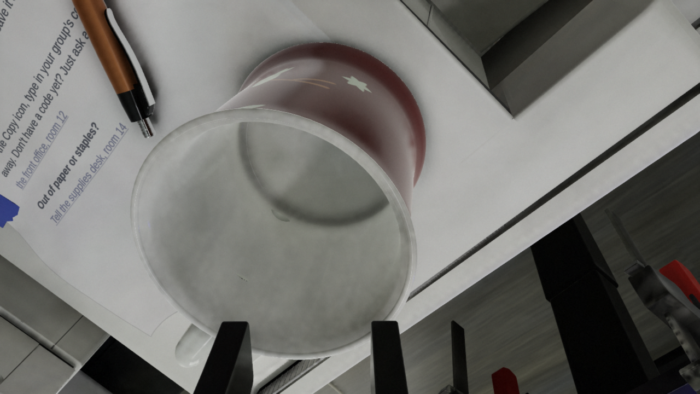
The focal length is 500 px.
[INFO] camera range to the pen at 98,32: 22.1 cm.
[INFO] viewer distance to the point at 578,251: 65.2 cm.
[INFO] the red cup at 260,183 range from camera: 24.6 cm.
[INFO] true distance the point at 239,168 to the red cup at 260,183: 1.5 cm.
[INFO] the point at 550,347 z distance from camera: 149.1 cm.
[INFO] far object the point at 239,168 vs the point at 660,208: The point at 660,208.
